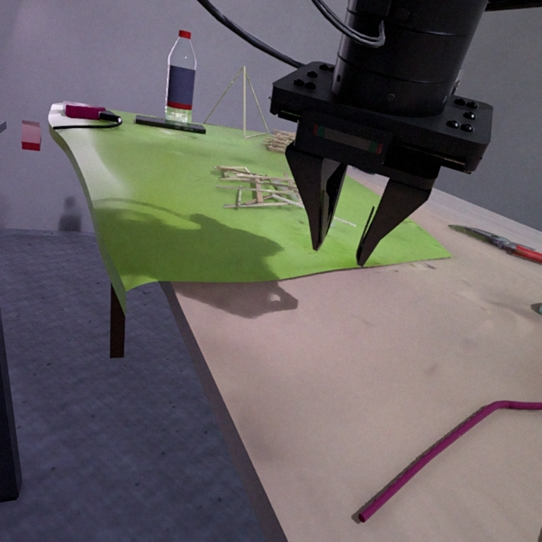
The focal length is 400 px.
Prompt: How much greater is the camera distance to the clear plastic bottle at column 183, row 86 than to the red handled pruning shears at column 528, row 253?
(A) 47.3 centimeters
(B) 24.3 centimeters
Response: A

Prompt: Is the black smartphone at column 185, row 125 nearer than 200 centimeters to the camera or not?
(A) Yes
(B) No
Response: A

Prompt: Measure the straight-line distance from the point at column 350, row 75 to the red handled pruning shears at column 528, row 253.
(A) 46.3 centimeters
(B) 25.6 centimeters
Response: A

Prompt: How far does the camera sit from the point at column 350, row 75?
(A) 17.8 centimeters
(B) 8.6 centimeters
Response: A

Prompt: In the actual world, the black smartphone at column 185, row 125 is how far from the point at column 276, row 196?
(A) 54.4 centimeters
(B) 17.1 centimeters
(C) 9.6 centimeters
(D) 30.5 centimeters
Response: A

